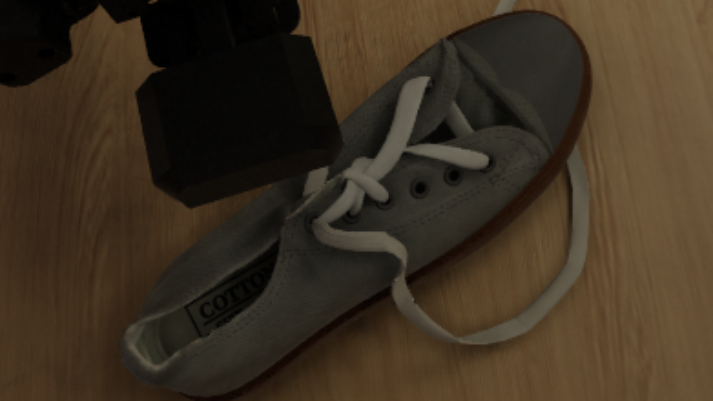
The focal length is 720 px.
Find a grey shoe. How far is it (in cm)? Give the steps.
Pixel: (465, 93)
Opposite edges: (167, 388), (581, 42)
Span in pixels = sqrt((581 - 167)^2 + (388 - 42)^2) = 540 px
Actual span ≈ 23.8 cm
Depth = focal length * actual span / span in pixels = 720 * 23.8 / 540 = 31.7 cm
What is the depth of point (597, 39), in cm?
38.5
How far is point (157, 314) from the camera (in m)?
0.29
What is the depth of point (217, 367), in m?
0.29
